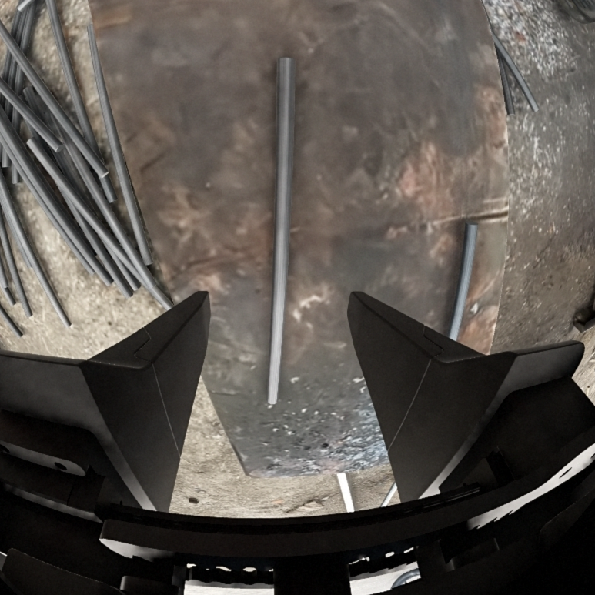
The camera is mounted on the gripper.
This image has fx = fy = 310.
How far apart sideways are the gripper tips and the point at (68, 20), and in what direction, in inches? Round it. For the point at (68, 20): 5 inches to the left.
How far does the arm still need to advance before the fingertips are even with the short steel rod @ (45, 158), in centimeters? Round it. Close to 6 centimeters.
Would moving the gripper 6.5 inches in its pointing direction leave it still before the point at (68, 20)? no
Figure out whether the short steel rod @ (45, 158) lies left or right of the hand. Going by the photo, left.
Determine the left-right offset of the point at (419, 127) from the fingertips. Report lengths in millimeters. Approximately 53 millimeters to the right.
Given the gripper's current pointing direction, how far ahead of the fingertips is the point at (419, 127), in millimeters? 15 millimeters ahead.
